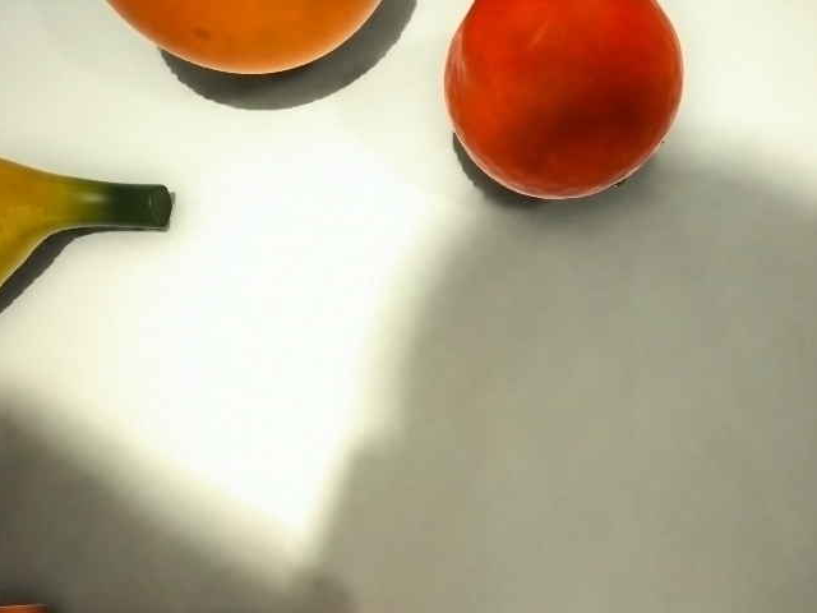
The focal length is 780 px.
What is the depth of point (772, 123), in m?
0.169
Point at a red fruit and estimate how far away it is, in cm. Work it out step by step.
Location: (529, 96)
Opposite edges: (445, 99), (681, 99)
Span in the image = 681 - 445 = 236 px
True span ≈ 4.4 cm
Depth = focal length × true span / span in the image = 780 × 4.4 / 236 = 14.5 cm
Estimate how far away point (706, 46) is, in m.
0.177
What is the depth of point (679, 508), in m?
0.146
